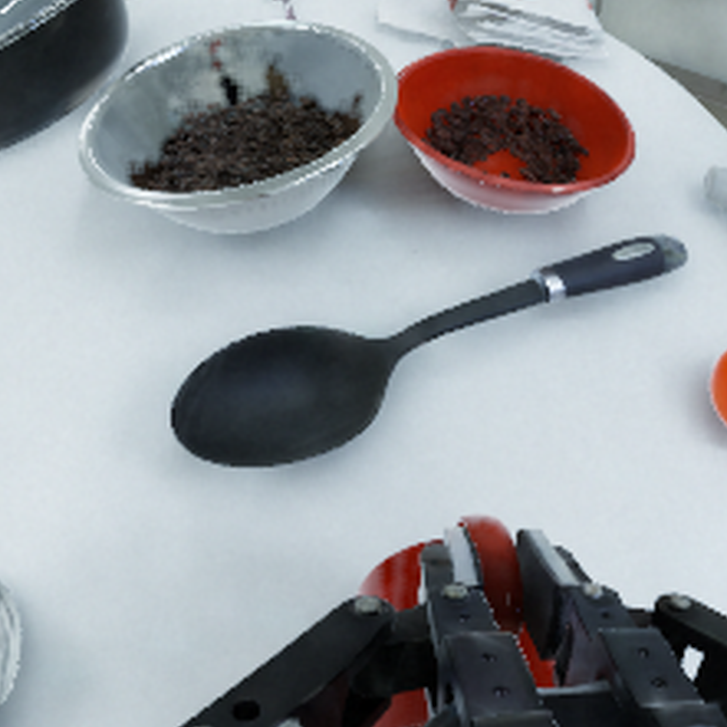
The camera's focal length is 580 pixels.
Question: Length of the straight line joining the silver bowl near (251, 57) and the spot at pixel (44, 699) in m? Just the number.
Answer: 0.442

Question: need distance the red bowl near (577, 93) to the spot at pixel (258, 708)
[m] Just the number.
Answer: 0.436

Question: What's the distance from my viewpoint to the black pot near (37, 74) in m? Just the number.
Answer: 0.406

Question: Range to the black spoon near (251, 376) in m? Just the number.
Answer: 0.303

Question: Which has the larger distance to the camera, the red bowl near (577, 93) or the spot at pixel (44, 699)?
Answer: red bowl near (577, 93)

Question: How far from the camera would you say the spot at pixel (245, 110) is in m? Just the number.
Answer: 0.414

